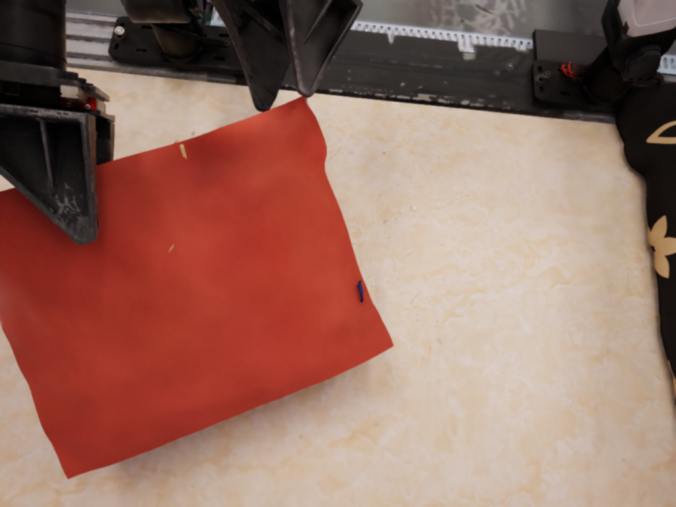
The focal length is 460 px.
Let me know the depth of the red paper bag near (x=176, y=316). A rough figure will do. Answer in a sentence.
Judging by eye, the red paper bag near (x=176, y=316) is 36 centimeters from the camera.
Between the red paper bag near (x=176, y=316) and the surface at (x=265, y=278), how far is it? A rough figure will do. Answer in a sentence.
The vector from the surface at (x=265, y=278) to the red paper bag near (x=176, y=316) has a length of 8 centimeters.
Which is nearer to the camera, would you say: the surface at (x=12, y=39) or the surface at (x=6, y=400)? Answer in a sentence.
Of the surface at (x=12, y=39) and the surface at (x=6, y=400), the lower depth value goes to the surface at (x=12, y=39).
